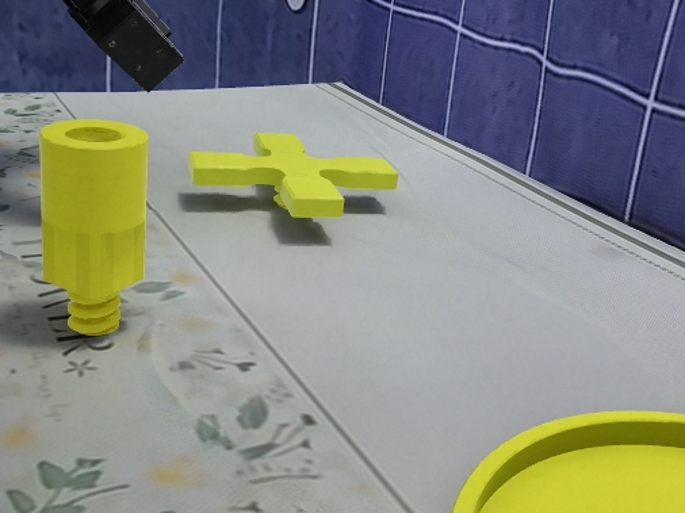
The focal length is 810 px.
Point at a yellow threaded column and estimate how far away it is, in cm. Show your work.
Pixel: (94, 265)
Endpoints: (93, 119), (93, 335)
Apparent span = 335 - 119 = 216 px
Physical span ≈ 9.0 cm
Distance from the camera = focal length × physical span / apparent span = 810 × 9.0 / 216 = 33.8 cm
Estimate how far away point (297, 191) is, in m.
0.457
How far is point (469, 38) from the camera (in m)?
0.671
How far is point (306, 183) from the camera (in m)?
0.472
